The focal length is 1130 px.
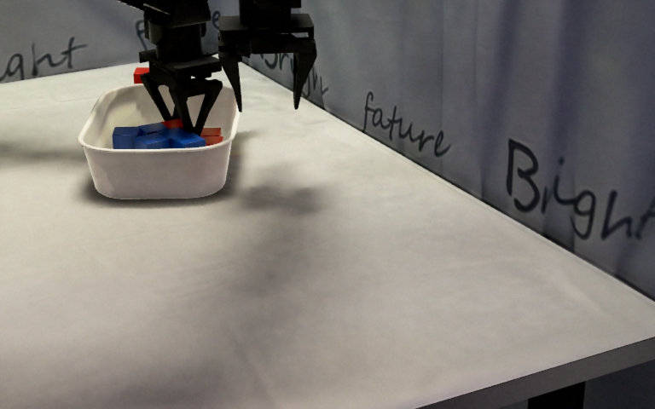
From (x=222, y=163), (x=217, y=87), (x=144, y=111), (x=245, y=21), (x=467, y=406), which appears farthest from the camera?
(x=144, y=111)

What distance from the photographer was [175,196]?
51.56 inches

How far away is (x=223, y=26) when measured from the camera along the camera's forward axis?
122.7 cm

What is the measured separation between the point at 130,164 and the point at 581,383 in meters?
0.551

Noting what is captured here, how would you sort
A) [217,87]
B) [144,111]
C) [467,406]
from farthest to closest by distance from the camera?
1. [144,111]
2. [217,87]
3. [467,406]

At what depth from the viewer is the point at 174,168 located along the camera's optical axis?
1.291 m

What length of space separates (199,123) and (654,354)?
2.155 ft

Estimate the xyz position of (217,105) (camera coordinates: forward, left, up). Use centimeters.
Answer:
(151.3, 14.7, 13.3)

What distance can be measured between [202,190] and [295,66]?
179 mm

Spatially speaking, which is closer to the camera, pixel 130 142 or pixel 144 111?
pixel 130 142

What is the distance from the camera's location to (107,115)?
1.459 meters

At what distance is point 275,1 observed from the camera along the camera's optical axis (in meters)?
1.205

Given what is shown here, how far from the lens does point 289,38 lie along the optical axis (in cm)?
122.7

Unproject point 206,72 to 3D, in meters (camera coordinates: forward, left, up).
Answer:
(1.424, 0.152, 0.166)

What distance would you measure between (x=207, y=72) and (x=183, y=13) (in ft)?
0.305

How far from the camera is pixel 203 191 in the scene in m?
1.312

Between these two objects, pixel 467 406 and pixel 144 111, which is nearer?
pixel 467 406

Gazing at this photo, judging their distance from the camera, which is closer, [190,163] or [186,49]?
[190,163]

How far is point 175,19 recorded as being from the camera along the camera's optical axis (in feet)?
4.451

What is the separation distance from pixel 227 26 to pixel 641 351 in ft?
1.807

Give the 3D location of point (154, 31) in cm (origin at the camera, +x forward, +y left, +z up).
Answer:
(138.2, 21.1, 21.2)

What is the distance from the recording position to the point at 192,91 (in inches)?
54.66

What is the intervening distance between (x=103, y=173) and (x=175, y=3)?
0.225m
